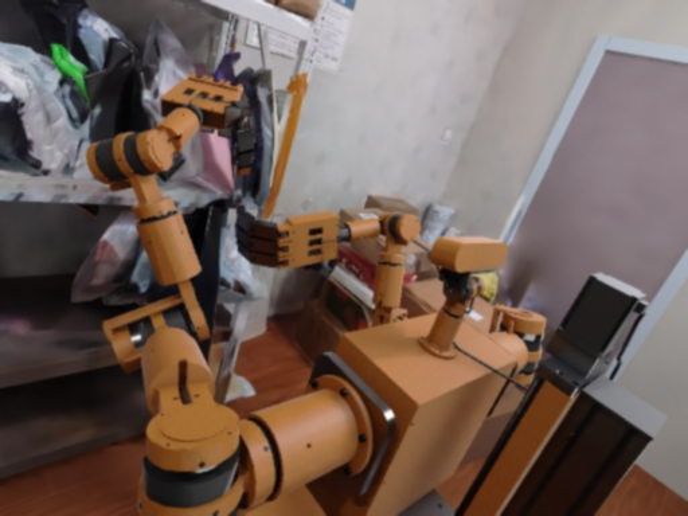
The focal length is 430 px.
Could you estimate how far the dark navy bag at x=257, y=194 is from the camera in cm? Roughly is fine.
~134 cm

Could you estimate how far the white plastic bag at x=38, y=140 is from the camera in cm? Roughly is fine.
~99 cm

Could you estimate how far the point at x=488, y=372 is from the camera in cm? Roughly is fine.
~68 cm

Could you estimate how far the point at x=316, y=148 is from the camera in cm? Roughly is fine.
~217 cm

